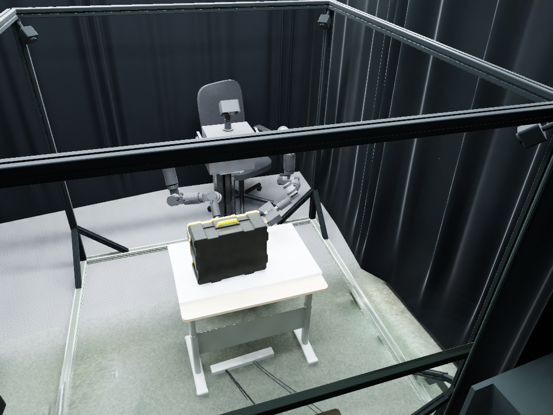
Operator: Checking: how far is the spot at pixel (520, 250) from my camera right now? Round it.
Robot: About 1.4m from the camera.
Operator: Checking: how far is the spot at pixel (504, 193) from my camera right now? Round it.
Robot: About 2.2m from the camera.
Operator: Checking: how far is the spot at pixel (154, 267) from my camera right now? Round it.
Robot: About 3.4m from the camera.
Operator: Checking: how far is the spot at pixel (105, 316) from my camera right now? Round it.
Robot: About 3.0m from the camera.
